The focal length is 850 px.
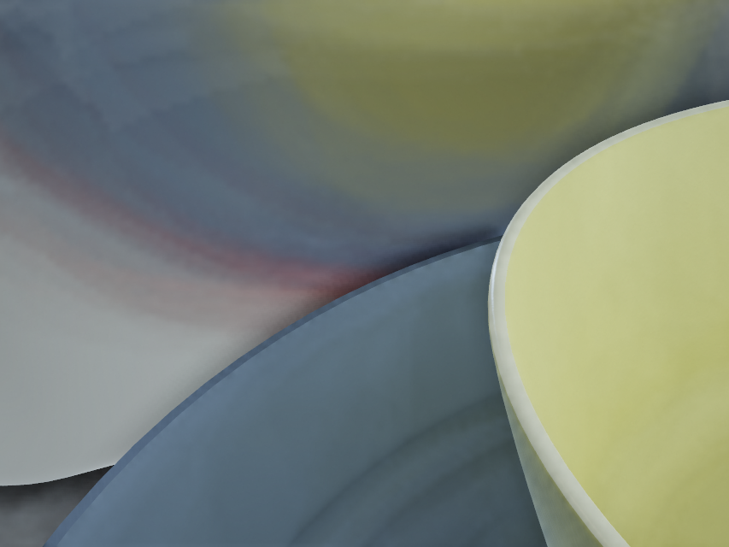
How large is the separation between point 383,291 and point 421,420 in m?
0.021

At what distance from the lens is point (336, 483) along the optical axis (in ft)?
0.392

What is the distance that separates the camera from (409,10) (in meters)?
0.111

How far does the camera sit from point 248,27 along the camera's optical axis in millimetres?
105

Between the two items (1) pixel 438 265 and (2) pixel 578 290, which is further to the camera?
(1) pixel 438 265

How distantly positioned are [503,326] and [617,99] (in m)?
0.071

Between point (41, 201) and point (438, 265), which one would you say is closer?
point (41, 201)

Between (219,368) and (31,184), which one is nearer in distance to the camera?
(31,184)

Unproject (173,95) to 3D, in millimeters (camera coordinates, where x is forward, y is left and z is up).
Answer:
(107, 24, 23)

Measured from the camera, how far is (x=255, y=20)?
4.12 inches

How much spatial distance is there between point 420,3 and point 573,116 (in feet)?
0.111

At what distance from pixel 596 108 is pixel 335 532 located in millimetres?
75

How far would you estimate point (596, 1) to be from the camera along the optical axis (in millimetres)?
120

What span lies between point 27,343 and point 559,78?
87mm

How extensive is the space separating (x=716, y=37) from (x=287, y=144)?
0.227 ft

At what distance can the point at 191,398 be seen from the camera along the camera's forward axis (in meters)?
0.107

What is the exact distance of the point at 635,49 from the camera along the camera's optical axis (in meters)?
0.127

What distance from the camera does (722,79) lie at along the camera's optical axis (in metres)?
0.137

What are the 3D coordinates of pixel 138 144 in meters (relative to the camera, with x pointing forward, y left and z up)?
(0.109, 0.029, 0.017)

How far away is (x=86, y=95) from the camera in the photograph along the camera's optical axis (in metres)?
0.103

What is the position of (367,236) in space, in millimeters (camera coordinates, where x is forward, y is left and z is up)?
(131, -1, 6)
